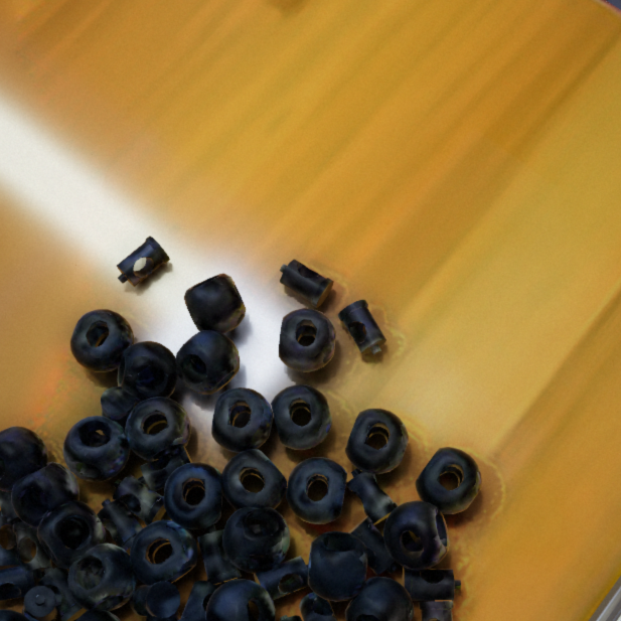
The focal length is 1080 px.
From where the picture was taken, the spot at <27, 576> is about 290 mm away.
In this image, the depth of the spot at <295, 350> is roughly 301 mm.
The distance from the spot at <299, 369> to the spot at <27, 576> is 92 mm.
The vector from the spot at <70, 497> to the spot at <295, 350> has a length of 73 mm.
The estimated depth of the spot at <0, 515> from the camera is 299 mm.
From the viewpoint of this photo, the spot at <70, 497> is 292 mm away.
